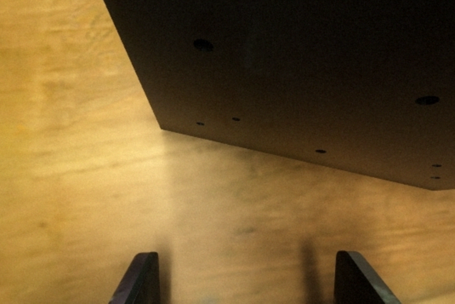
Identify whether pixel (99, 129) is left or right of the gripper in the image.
Left.
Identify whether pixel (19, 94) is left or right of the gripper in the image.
Left.
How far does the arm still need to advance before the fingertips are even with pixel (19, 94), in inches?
1.7 in.
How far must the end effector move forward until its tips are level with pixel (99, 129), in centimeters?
4.0 cm.
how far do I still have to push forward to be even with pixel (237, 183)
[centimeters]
3.7 cm.
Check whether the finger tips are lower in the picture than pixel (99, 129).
Yes.
